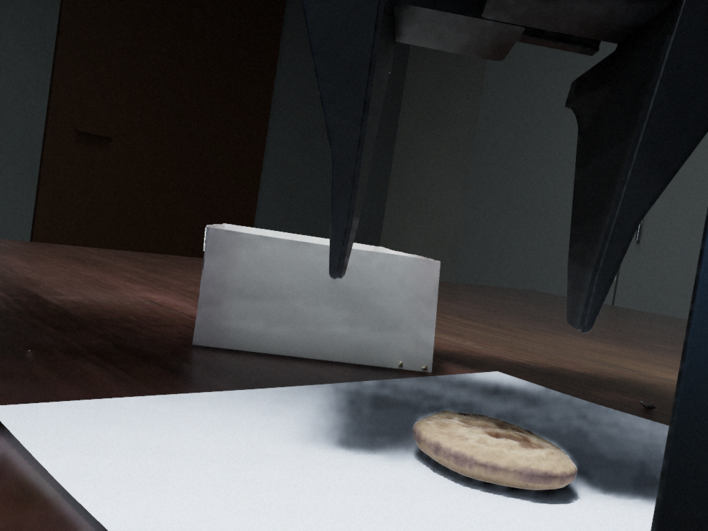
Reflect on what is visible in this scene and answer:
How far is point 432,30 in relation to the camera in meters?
0.226

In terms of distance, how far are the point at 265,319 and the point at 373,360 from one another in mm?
49

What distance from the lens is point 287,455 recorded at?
156 mm

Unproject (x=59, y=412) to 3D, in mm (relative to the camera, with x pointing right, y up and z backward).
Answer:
(-70, -35, -158)

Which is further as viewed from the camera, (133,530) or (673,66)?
(673,66)

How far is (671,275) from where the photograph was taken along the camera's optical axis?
1.766 metres

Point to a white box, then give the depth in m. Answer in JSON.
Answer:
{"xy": [254, 301], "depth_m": 0.277}

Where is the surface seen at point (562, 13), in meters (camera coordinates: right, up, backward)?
(0.056, 0.068, -0.181)

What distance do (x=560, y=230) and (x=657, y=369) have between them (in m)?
1.680

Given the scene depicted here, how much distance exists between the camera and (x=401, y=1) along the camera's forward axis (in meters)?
0.203

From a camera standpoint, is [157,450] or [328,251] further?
[328,251]

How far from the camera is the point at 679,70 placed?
0.150 metres

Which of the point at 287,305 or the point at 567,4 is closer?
the point at 567,4

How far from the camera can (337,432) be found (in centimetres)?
17.9

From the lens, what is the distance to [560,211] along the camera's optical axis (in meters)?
2.034

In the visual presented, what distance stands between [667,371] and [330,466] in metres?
0.327

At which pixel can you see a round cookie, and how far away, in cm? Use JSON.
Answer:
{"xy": [512, 451], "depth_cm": 15.4}

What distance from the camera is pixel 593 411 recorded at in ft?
0.834

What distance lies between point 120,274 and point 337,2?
37.8cm
